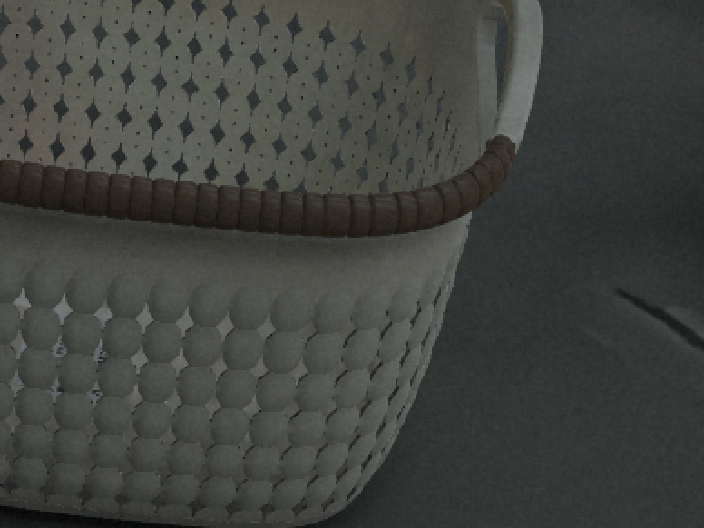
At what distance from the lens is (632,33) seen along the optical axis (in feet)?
3.718

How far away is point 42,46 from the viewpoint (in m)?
0.873

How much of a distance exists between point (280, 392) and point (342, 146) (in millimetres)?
196

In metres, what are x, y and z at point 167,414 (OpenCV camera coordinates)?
(-0.058, 0.048, 0.709)

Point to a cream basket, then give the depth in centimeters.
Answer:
(22, 280), 67.6 centimeters

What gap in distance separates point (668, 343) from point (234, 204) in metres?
0.303

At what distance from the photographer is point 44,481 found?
28.76 inches

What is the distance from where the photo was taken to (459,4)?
817 millimetres

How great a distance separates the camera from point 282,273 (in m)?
0.677

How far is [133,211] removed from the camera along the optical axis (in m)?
0.649

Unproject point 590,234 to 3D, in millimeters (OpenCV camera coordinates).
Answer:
(102, -12, 964)

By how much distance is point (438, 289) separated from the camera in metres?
0.716

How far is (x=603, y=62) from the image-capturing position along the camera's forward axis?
1102mm
